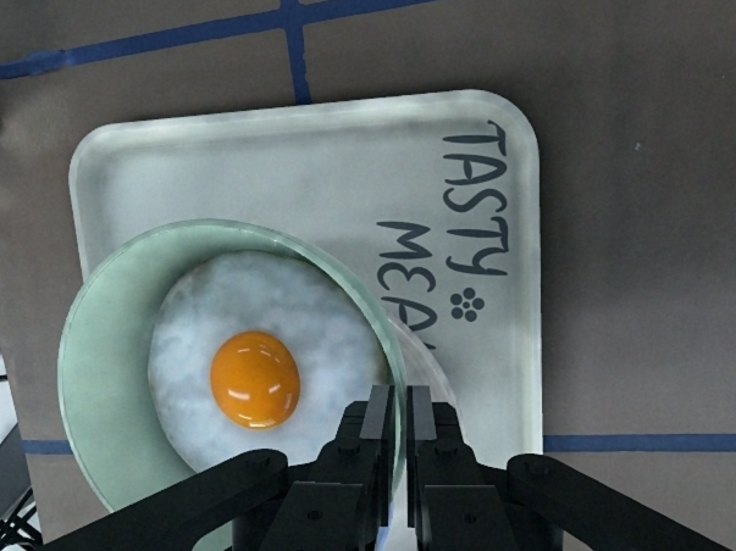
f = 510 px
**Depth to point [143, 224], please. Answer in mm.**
roughly 316 millimetres

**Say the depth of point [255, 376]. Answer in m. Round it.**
roughly 0.17 metres

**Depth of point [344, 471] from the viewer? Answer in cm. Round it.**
roughly 10 centimetres

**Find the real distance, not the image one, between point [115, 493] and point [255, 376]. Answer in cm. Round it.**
roughly 7 centimetres

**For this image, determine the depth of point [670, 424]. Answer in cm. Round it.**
roughly 26 centimetres

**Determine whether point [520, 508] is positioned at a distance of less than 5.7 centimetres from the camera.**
no

